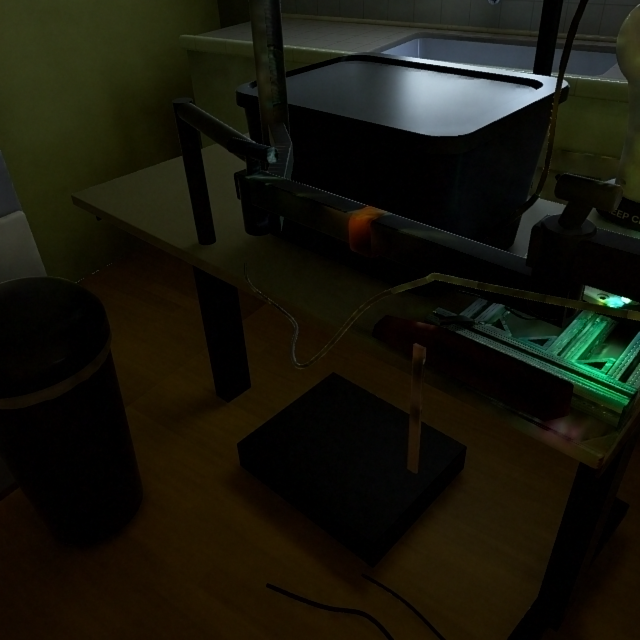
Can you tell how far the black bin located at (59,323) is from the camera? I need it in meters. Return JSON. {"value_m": 1.17}
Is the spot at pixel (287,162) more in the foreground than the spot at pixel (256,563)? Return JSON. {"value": true}
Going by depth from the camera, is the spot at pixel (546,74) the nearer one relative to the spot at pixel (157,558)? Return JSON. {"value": true}
